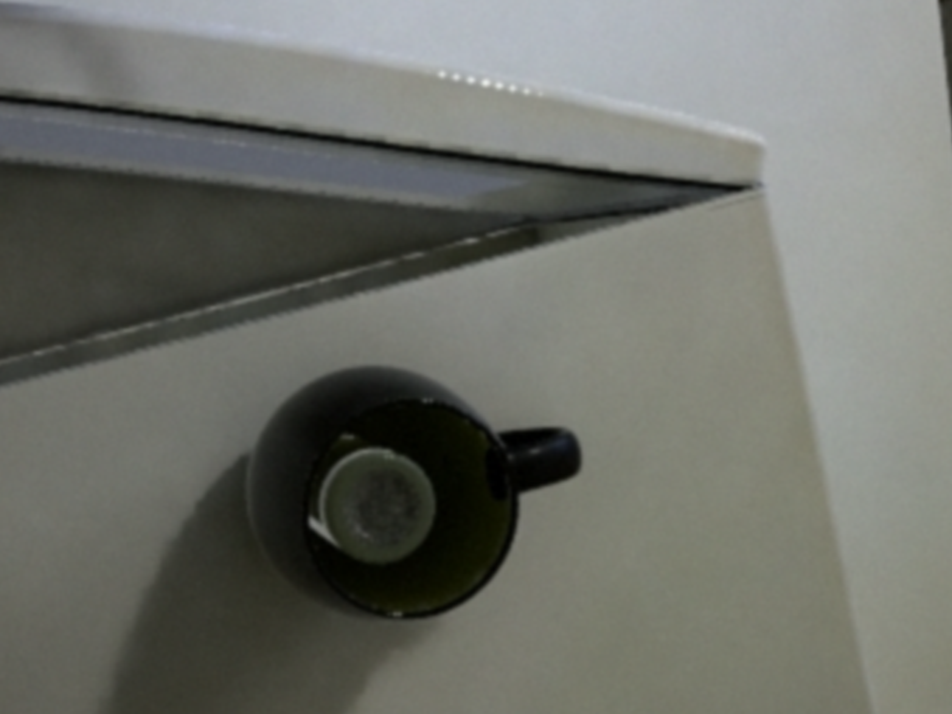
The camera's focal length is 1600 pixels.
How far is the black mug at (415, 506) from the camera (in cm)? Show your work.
Real size ≈ 11.1 cm
Endpoints: (254, 446), (511, 543)
Apparent size = √((511 − 254)² + (543 − 446)²) = 275 px
Depth = focal length × real size / apparent size = 1600 × 11.1 / 275 = 64.6 cm
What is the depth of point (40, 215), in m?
0.978
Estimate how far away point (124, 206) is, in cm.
99.0
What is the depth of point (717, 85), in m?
1.081
